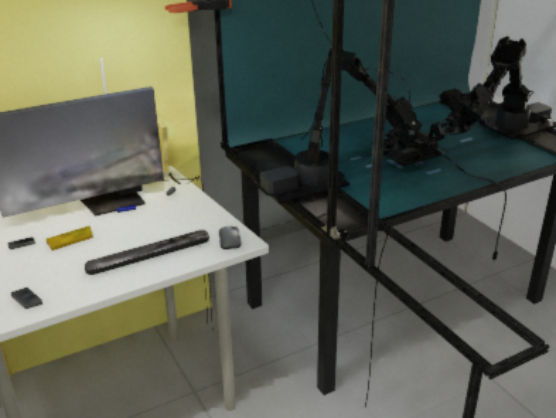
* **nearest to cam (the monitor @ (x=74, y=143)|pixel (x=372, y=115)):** the monitor @ (x=74, y=143)
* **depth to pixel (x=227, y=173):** 3.07 meters
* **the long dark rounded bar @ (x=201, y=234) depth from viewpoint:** 2.02 meters
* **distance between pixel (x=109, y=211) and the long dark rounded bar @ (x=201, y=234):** 0.36 meters
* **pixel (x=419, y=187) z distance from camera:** 2.26 meters
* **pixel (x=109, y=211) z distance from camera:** 2.18 meters
